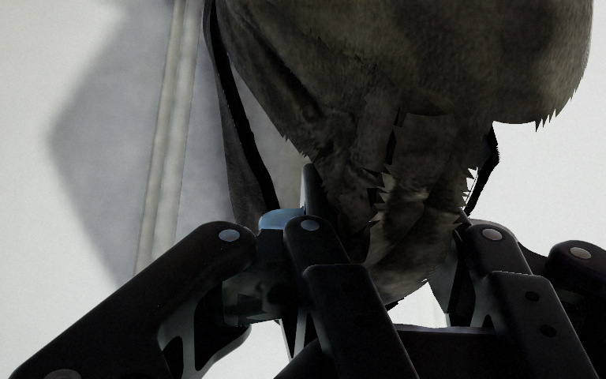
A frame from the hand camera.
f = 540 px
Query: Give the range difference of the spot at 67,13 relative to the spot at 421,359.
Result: 164 millimetres
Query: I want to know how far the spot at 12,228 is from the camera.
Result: 209 millimetres
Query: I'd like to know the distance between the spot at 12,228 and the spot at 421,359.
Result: 177 millimetres
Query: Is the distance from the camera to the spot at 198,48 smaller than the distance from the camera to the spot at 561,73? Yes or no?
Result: no
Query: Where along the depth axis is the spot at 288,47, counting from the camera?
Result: 119 millimetres
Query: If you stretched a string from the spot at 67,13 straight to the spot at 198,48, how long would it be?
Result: 67 millimetres
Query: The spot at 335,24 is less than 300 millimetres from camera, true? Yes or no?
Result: yes
